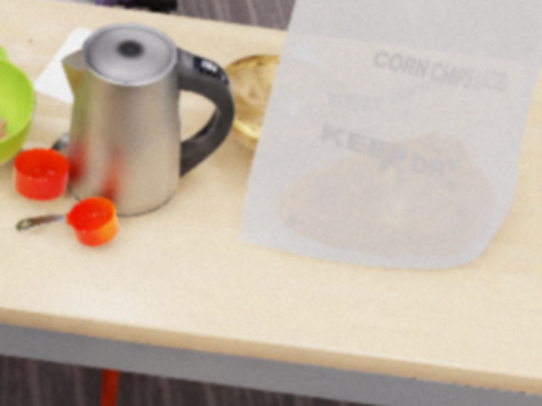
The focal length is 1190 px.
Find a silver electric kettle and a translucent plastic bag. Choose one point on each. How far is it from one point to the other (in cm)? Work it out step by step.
Silver electric kettle: pixel (115, 68), depth ≈ 143.8 cm
Translucent plastic bag: pixel (406, 169), depth ≈ 145.5 cm
Gap in the image plane ≈ 37.6 cm
Depth gap = 145.5 - 143.8 = 1.7 cm
Straight-line distance = sqrt(gap in the image plane^2 + depth gap^2) = sqrt(37.6^2 + 1.7^2) = 37.6 cm
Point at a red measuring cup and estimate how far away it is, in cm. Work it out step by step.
Position in the image: (33, 172)
Opposite edges: (14, 164), (67, 166)
Size in the image = sqrt((67 - 14)^2 + (166 - 164)^2) = 53 px
Real size ≈ 7.1 cm
Distance from the camera = focal length * real size / size in the image = 1190 * 7.1 / 53 = 159.4 cm
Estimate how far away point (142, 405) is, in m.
2.519
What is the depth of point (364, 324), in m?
1.493
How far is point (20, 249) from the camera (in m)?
1.535
